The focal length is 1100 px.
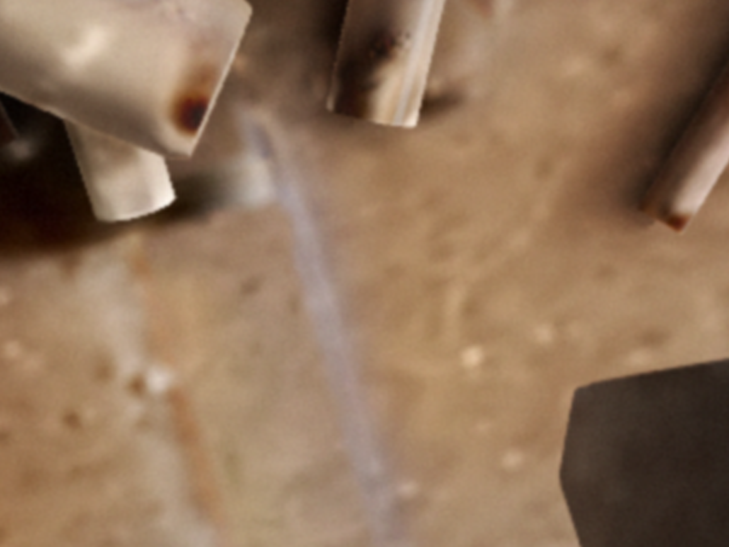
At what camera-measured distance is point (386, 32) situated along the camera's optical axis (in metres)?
0.14

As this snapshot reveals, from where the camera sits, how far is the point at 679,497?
3.21 inches

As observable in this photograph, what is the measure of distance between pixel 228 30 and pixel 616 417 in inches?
2.36

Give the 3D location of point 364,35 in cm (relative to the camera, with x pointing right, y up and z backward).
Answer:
(0.0, 3.2, -14.5)

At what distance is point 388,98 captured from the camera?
146mm

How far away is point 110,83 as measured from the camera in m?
0.12

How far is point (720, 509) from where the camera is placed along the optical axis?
7.5 cm

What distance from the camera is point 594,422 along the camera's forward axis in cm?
9.9

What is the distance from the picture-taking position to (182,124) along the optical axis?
122mm

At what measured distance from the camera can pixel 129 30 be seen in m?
0.12

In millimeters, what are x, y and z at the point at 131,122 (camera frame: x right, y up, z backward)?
(-26, 17, -123)

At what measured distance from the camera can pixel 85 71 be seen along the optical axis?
0.12 metres

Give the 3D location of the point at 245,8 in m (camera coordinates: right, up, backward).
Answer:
(-0.014, 0.031, -0.126)
